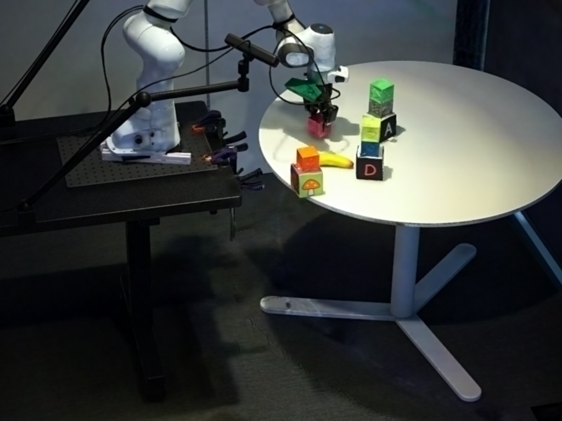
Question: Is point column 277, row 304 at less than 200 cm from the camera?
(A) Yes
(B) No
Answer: (B) No

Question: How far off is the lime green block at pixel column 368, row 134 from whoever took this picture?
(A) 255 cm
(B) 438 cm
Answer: (B) 438 cm

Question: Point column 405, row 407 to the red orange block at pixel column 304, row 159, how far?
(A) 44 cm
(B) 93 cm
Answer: (B) 93 cm

